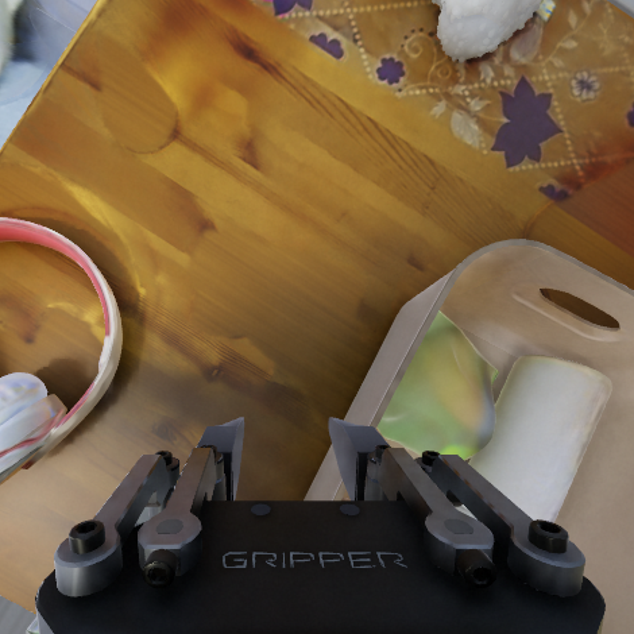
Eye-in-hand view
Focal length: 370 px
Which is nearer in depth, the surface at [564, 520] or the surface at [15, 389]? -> Should be the surface at [15, 389].
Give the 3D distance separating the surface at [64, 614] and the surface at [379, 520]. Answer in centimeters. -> About 5.9 cm, straight-line.
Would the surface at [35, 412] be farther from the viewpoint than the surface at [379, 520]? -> Yes
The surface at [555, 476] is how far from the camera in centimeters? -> 27.6 cm, roughly.
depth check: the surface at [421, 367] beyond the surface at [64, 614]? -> Yes
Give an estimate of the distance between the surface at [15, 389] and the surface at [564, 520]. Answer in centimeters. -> That's roughly 42.0 cm.
